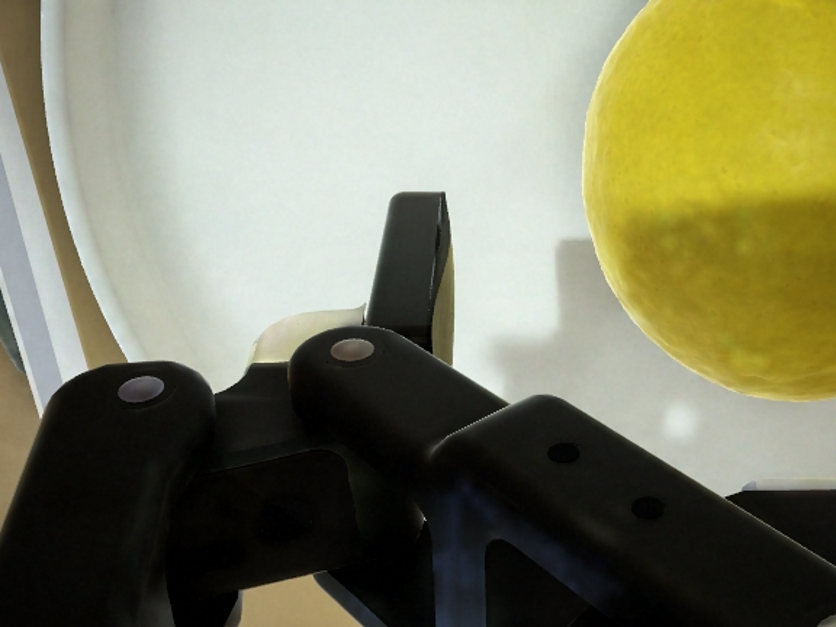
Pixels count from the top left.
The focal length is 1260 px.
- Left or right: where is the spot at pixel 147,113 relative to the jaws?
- left
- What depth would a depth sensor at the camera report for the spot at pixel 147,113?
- 0.211 metres
